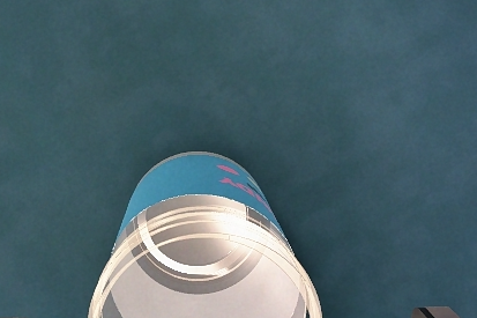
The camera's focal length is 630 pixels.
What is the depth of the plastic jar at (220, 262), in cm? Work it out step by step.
Real size: about 4.5 cm
Endpoints: (107, 262), (298, 262)
Apparent size = 298 - 107 = 191 px
Distance = focal length * real size / apparent size = 630 * 4.5 / 191 = 14.8 cm
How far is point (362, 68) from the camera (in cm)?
23.8
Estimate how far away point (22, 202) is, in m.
0.25
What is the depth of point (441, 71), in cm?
23.8
